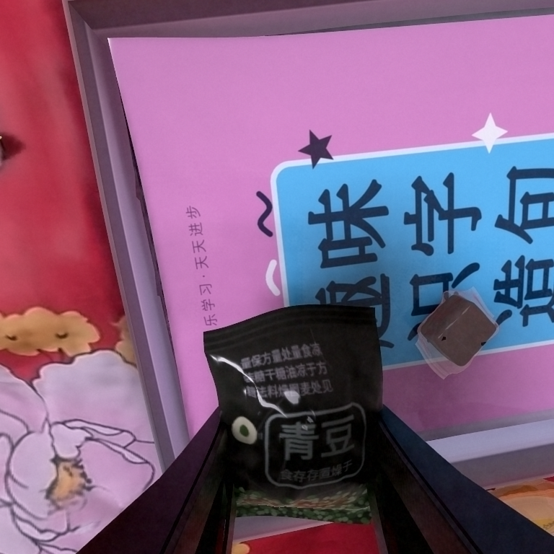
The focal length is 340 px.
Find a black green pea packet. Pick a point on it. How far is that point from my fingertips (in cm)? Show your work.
Where the fingertips would meet: at (297, 423), depth ~ 9.9 cm
Black green pea packet: at (303, 414), depth ~ 8.3 cm
Forward = object depth - fingertip depth = 8.3 - 9.9 = -1.6 cm
Right of the fingertips ~ 0.0 cm
Down from the fingertips ~ -0.9 cm
Straight-line distance = sqrt(forward**2 + right**2 + down**2) = sqrt((-1.6)**2 + 0.0**2 + (-0.9)**2) = 1.8 cm
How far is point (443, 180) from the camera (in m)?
0.165
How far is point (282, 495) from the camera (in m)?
0.086
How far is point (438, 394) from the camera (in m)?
0.191
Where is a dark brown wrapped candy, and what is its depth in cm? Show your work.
Location: (454, 327)
Edge pixels: (426, 362), (482, 299)
Apparent size = sqrt((482 - 426)**2 + (362 - 299)**2) = 84 px
Actual size ~ 4.2 cm
Depth = focal length * actual size / apparent size = 340 * 4.2 / 84 = 17.0 cm
